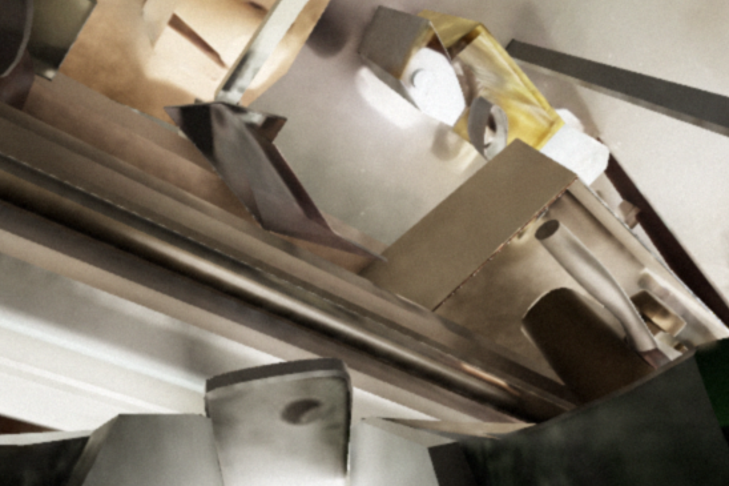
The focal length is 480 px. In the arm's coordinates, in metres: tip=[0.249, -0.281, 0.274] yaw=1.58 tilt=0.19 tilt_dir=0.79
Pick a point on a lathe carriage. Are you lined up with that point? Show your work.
Lathe carriage: pixel (612, 337)
Going straight down, the gripper lands at: (241, 72)
Gap right in the image ≈ 0.177 m
Gap up in the image ≈ -0.099 m
Image right, in the arm's axes = (cos(yaw), sin(yaw)) = (cos(1.58), sin(1.58)) = (-0.009, 1.000)
Image up, in the arm's axes = (-sin(yaw), cos(yaw)) = (-1.000, -0.009)
Move = gap right · image right + gap up · image up = 0.177 · (-0.009, 1.000) + (-0.099) · (-1.000, -0.009) = (0.097, 0.178) m
New position = tip + move = (0.249, -0.281) + (0.097, 0.178) = (0.346, -0.103) m
Distance to move = √(0.097² + 0.178²) = 0.203 m
Lined up (within 0.02 m)? 0.203 ≥ 0.02, so no
